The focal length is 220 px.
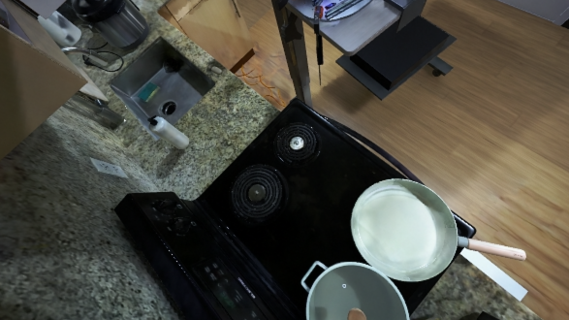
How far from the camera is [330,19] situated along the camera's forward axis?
685 millimetres

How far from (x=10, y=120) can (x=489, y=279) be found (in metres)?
1.159

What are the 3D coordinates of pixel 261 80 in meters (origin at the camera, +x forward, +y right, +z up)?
(2.092, -0.214, 0.741)

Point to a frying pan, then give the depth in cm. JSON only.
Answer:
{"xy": [395, 232], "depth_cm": 67.4}

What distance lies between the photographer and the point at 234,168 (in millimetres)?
866

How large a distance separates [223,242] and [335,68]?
177.5cm

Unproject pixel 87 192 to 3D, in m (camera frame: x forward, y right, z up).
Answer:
(0.615, -0.535, -0.089)

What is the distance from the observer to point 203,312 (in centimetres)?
46.4

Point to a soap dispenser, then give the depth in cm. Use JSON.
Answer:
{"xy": [171, 134], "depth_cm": 89.9}

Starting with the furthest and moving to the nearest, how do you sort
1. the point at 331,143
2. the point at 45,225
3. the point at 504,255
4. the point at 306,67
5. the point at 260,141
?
the point at 306,67 > the point at 260,141 > the point at 331,143 > the point at 504,255 > the point at 45,225

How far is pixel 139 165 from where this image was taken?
1023 mm

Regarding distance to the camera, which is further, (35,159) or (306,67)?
(306,67)

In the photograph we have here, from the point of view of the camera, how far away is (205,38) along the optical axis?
67.48 inches

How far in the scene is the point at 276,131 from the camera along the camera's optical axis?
34.71 inches

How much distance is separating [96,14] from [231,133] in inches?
33.68

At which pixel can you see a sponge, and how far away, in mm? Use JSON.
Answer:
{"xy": [146, 92], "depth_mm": 1320}

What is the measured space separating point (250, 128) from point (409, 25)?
1.304 meters

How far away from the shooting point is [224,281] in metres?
0.543

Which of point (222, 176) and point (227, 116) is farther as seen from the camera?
point (227, 116)

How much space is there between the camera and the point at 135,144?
1.070 m
